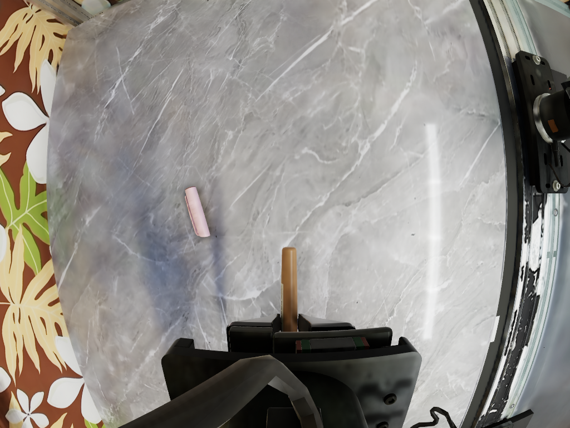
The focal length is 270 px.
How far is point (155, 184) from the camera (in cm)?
31.3
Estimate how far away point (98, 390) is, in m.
0.359
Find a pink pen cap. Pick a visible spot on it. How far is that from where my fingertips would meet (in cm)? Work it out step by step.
Where the fingertips would meet: at (289, 320), depth ≈ 18.8 cm
Pink pen cap: at (192, 192), depth ≈ 29.5 cm
Forward = object depth − fingertip depth = 29.5 − 18.8 = 10.7 cm
Right of the fingertips ≈ -10.8 cm
Down from the fingertips ≈ -10.2 cm
Total distance = √(forward² + right² + down²) = √(10.7² + (-10.8)² + (-10.2)²) = 18.3 cm
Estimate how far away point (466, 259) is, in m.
0.281
